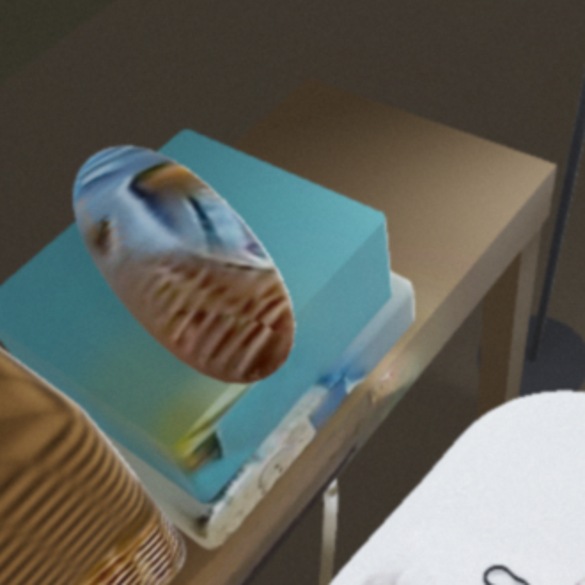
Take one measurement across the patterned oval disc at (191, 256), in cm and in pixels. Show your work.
Actual size ≈ 14.7 cm
Edge pixels: (129, 311), (237, 216)
Apparent size = √((237 − 129)² + (311 − 216)²) = 144 px
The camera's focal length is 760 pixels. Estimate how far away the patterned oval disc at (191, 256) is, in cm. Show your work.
Depth = focal length × actual size / apparent size = 760 × 14.7 / 144 = 77.6 cm
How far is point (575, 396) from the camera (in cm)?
117.6
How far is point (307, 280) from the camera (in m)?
0.765
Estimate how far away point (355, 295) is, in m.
0.822
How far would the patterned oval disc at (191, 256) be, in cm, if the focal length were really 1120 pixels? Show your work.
Depth = focal length × actual size / apparent size = 1120 × 14.7 / 144 = 114.3 cm
